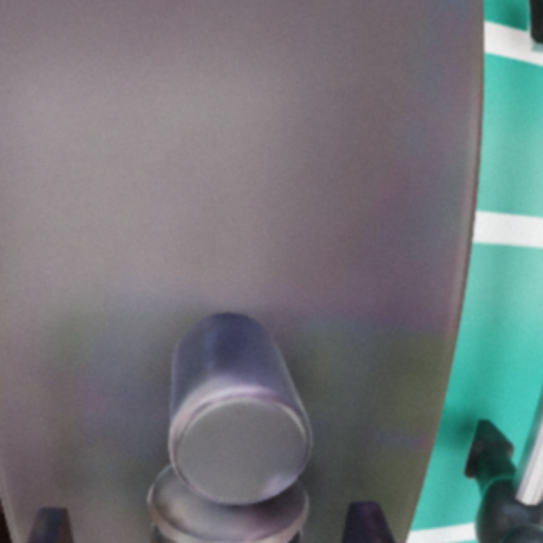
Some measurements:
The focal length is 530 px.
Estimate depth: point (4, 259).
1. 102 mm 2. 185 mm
1
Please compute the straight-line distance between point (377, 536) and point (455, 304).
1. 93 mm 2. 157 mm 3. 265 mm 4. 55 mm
4
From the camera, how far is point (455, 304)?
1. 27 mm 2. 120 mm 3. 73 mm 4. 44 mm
2
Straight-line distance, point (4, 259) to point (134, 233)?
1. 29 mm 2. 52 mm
1
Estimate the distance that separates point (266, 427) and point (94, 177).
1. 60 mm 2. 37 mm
1
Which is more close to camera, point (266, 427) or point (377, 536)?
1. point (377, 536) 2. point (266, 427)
2
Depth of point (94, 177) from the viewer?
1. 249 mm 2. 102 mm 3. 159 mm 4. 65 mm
2
